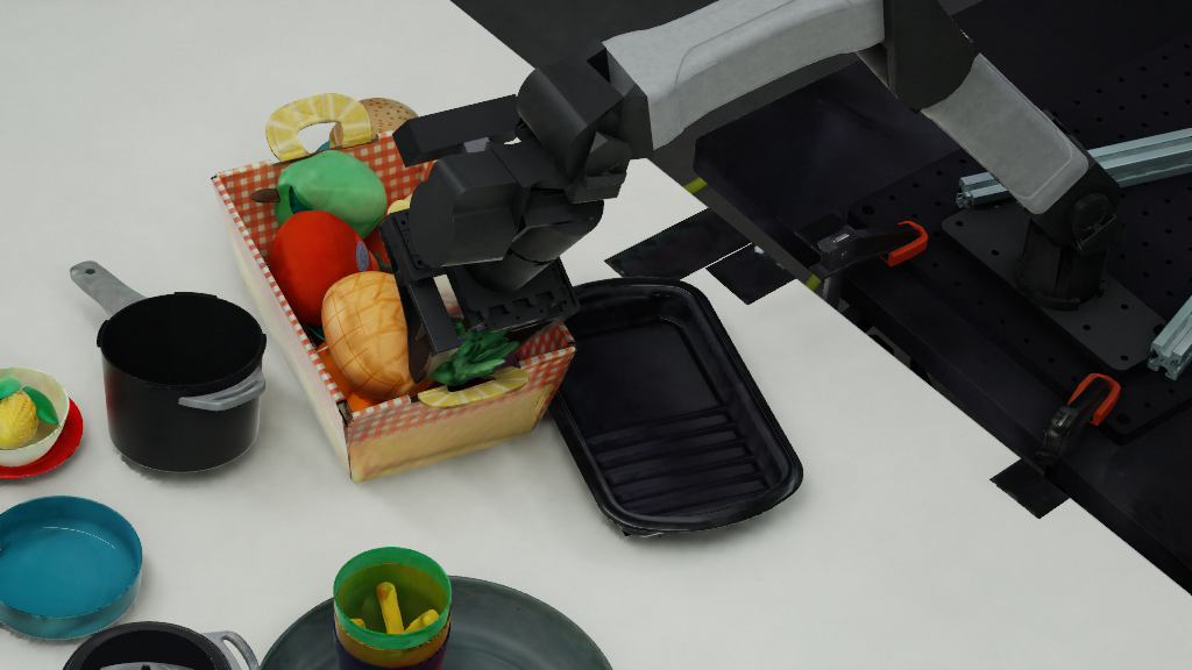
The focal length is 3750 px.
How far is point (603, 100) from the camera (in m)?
2.41
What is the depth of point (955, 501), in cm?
268.7
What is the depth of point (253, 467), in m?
2.66
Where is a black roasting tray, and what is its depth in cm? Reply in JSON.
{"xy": [647, 414], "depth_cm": 272.4}
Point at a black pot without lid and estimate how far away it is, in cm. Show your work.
Location: (212, 358)
Endpoints: (103, 376), (266, 336)
Apparent span = sqrt((266 - 103)^2 + (376 - 336)^2) = 168 px
Actual span: about 11.7 cm
Depth = focal length * actual span / apparent span = 3750 * 11.7 / 168 = 261.2 cm
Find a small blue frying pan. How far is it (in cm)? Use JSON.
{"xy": [49, 549], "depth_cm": 258.4}
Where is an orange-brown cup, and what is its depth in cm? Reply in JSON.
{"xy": [385, 654], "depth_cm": 240.5}
